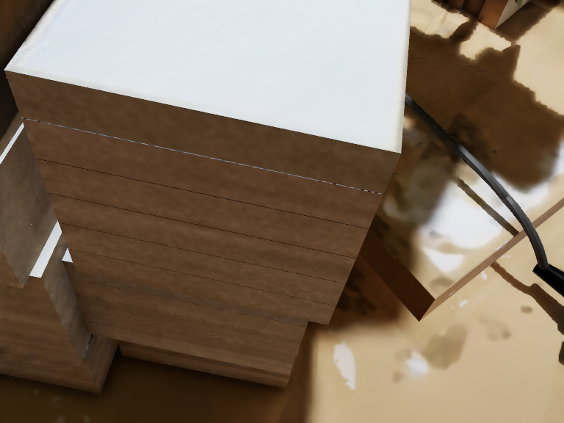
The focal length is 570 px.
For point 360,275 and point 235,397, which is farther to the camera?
point 360,275

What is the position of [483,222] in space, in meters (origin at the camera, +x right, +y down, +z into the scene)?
(0.143, 0.008, 0.407)

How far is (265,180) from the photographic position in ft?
0.538

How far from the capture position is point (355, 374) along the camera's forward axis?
0.367m

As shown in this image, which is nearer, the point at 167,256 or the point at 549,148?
the point at 167,256

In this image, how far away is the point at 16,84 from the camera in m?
0.150

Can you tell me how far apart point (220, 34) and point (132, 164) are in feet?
0.150

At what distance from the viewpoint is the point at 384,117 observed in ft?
0.501

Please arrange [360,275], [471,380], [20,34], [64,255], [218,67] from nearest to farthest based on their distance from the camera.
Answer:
[218,67], [20,34], [64,255], [471,380], [360,275]

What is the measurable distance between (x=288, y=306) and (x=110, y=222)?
0.075 metres

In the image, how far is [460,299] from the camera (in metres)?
0.408

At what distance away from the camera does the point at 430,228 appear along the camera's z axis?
398 millimetres

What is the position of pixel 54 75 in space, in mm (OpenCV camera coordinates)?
(-59, -35, 148)

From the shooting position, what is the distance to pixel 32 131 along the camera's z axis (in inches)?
6.49

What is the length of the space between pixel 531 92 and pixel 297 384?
32.5 centimetres

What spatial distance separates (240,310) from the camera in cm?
24.3

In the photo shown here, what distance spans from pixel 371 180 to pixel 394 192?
264 mm
